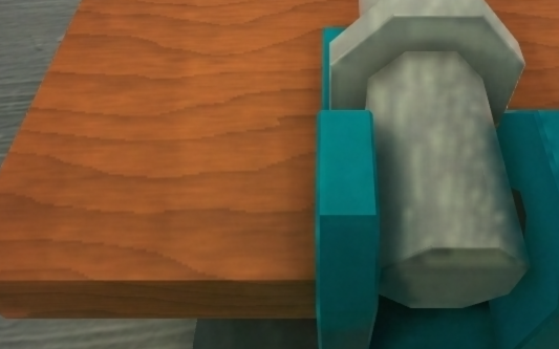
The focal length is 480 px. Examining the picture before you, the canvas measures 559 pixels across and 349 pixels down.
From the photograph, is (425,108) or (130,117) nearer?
(425,108)

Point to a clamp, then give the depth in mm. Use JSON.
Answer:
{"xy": [482, 281], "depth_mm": 38}

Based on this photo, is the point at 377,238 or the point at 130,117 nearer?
the point at 377,238

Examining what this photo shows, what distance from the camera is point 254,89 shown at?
84 mm

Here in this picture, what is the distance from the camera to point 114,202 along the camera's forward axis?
71 mm

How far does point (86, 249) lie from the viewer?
0.067 m

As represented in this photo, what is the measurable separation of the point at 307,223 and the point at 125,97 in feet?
0.131

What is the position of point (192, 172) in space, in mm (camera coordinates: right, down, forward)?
(-13, 0, 74)

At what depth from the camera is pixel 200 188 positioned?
7.2 centimetres

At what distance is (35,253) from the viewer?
67mm

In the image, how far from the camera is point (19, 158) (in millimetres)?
78

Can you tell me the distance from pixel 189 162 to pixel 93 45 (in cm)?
3.5

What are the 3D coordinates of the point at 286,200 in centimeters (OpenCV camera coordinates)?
(0.1, 0.4, 6.9)

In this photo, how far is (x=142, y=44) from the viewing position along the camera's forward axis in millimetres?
93

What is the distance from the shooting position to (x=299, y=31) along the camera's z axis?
9.2 centimetres

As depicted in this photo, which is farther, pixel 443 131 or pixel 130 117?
pixel 130 117

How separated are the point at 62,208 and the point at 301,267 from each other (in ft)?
0.117
